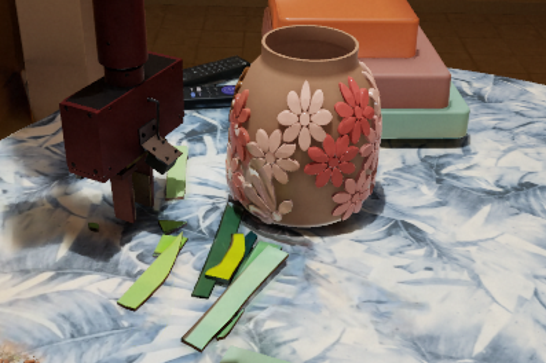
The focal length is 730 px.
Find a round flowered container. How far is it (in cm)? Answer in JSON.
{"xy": [295, 87], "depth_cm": 70.2}
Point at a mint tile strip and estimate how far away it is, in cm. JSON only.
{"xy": [245, 283], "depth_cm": 68.6}
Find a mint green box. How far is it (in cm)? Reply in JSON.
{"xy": [422, 124], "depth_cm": 91.0}
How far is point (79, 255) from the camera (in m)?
0.732
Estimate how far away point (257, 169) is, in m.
0.736
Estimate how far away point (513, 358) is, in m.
0.624
